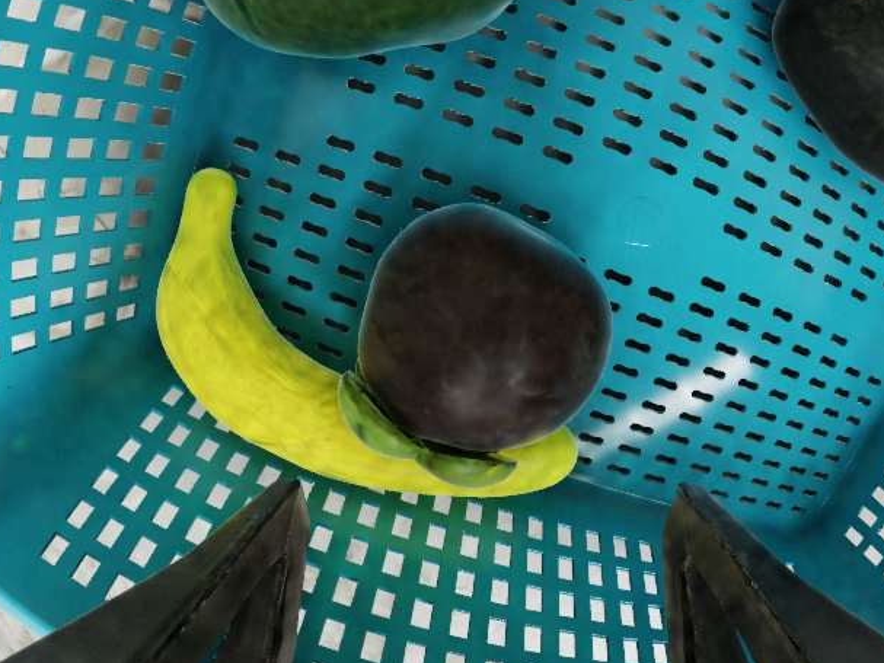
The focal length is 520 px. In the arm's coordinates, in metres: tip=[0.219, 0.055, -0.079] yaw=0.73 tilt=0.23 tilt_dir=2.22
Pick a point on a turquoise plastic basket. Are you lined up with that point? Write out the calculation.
Turquoise plastic basket: at (628, 219)
Where the gripper would land: (486, 470)
Gap right in the picture: about 0.040 m
Gap up in the picture: about 0.053 m
Picture right, in the arm's axes = (cos(yaw), sin(yaw)) = (cos(0.73), sin(0.73)) = (0.745, 0.667)
Picture up, in the arm's axes = (-sin(yaw), cos(yaw)) = (-0.667, 0.745)
Move = gap right * picture right + gap up * picture up = 0.040 * (0.745, 0.667) + 0.053 * (-0.667, 0.745) = (-0.006, 0.066) m
Target = tip + move = (0.219, 0.055) + (-0.006, 0.066) = (0.213, 0.121) m
Length of the move = sqrt((-0.006)^2 + 0.066^2) = 0.066 m
Lined up (within 0.02 m)? 0.066 >= 0.02, so no
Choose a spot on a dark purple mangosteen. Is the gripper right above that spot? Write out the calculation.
Dark purple mangosteen: at (501, 290)
Where the gripper would land: (486, 470)
Gap right in the picture: about 0.002 m
Gap up in the picture: about 0.043 m
Picture right, in the arm's axes = (cos(yaw), sin(yaw)) = (cos(0.73), sin(0.73)) = (0.745, 0.667)
Picture up, in the arm's axes = (-sin(yaw), cos(yaw)) = (-0.667, 0.745)
Move = gap right * picture right + gap up * picture up = 0.002 * (0.745, 0.667) + 0.043 * (-0.667, 0.745) = (-0.027, 0.033) m
Target = tip + move = (0.219, 0.055) + (-0.027, 0.033) = (0.192, 0.088) m
Length of the move = sqrt((-0.027)^2 + 0.033^2) = 0.043 m
Lined up (within 0.02 m)? 0.043 >= 0.02, so no
